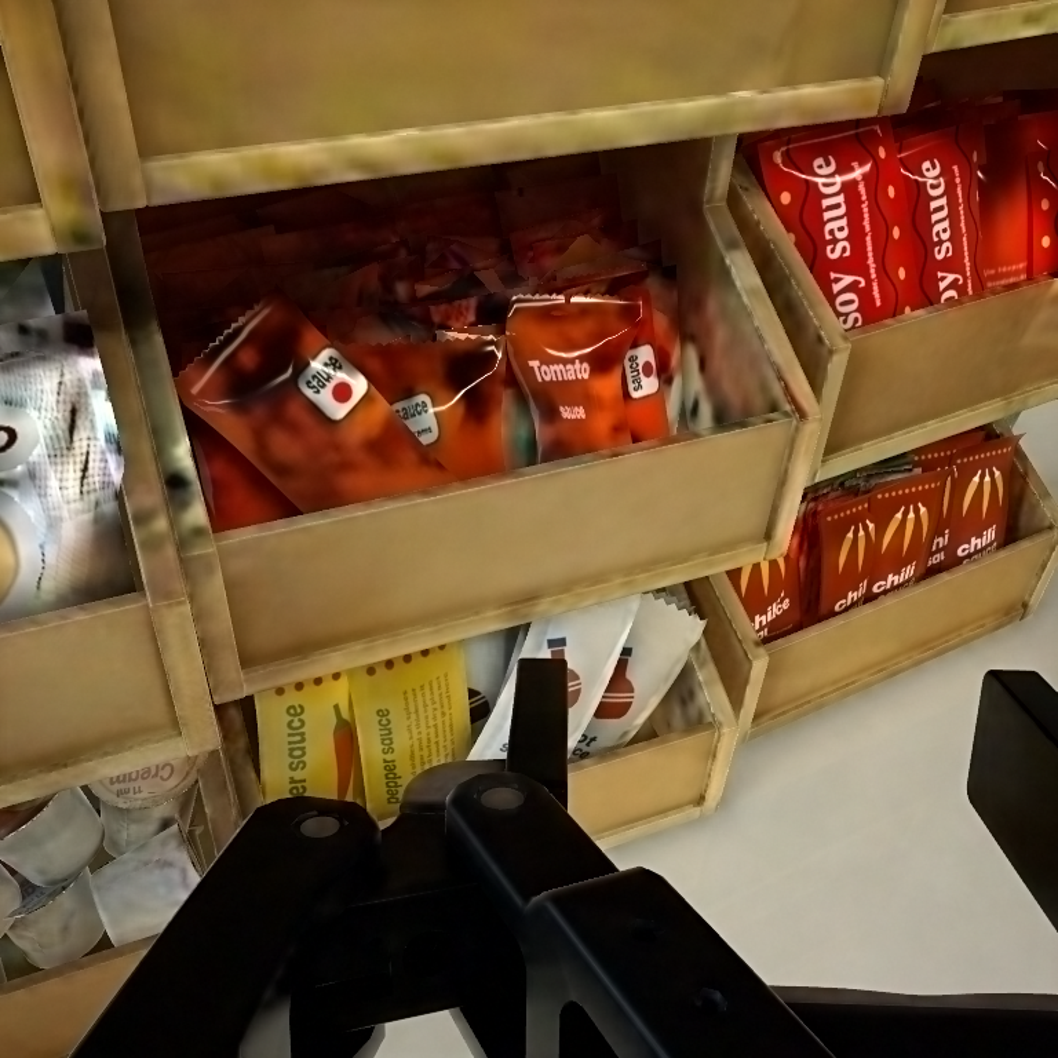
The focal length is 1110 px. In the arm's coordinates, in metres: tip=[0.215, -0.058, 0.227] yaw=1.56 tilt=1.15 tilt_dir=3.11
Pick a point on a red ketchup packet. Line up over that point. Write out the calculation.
Red ketchup packet: pixel (329, 462)
Going straight down, the gripper lands: below the picture
Gap right in the picture ≈ -0.084 m
Gap up in the picture ≈ 0.099 m
Picture right, in the arm's axes = (cos(yaw), sin(yaw)) = (cos(1.56), sin(1.56)) = (0.011, 1.000)
Picture up, in the arm's axes = (-sin(yaw), cos(yaw)) = (-1.000, 0.011)
Move = gap right * picture right + gap up * picture up = -0.084 * (0.011, 1.000) + 0.099 * (-1.000, 0.011) = (-0.100, -0.083) m
Target = tip + move = (0.215, -0.058) + (-0.100, -0.083) = (0.115, -0.141) m
Distance to move = sqrt((-0.100)^2 + (-0.083)^2) = 0.130 m
Already lined up (within 0.02 m)? 0.130 >= 0.02, so no
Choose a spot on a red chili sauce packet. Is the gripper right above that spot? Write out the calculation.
Red chili sauce packet: pixel (792, 602)
Going straight down, the gripper lands: below the picture
Gap right in the picture ≈ 0.073 m
Gap up in the picture ≈ 0.203 m
Picture right, in the arm's axes = (cos(yaw), sin(yaw)) = (cos(1.56), sin(1.56)) = (0.011, 1.000)
Picture up, in the arm's axes = (-sin(yaw), cos(yaw)) = (-1.000, 0.011)
Move = gap right * picture right + gap up * picture up = 0.073 * (0.011, 1.000) + 0.203 * (-1.000, 0.011) = (-0.202, 0.075) m
Target = tip + move = (0.215, -0.058) + (-0.202, 0.075) = (0.013, 0.017) m
Distance to move = sqrt((-0.202)^2 + 0.075^2) = 0.215 m
Lined up (within 0.02 m)? 0.215 >= 0.02, so no
